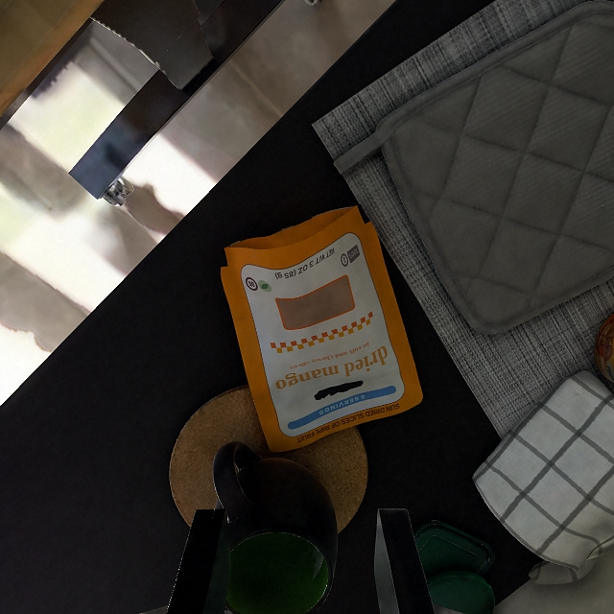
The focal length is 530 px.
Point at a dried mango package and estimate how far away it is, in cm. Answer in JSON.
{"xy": [344, 301], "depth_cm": 41.7}
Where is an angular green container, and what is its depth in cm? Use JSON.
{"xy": [438, 537], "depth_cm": 52.3}
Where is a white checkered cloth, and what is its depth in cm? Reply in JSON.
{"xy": [575, 451], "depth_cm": 46.5}
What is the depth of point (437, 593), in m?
0.535
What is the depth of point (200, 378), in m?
0.470
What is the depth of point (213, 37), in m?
0.952
